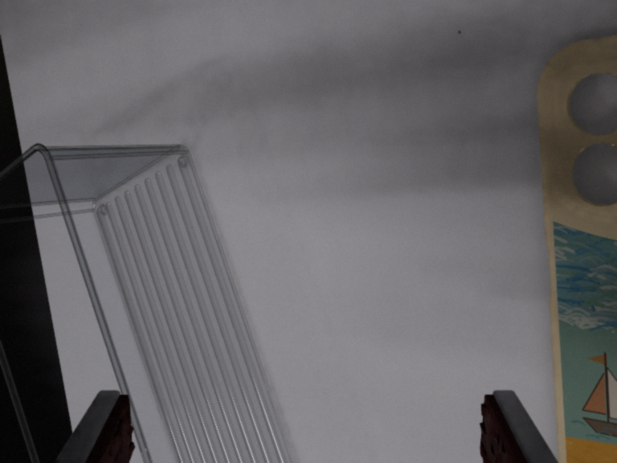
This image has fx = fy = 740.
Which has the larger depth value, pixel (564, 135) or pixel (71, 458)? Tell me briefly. Looking at pixel (564, 135) and pixel (71, 458), the one further back is pixel (564, 135).
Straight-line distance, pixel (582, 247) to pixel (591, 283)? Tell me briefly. The estimated distance from pixel (591, 283) to pixel (582, 247) is 11 millimetres.
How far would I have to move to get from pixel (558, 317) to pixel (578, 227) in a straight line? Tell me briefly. Measured point to point, pixel (558, 317) and pixel (578, 227) are 30 millimetres apart.
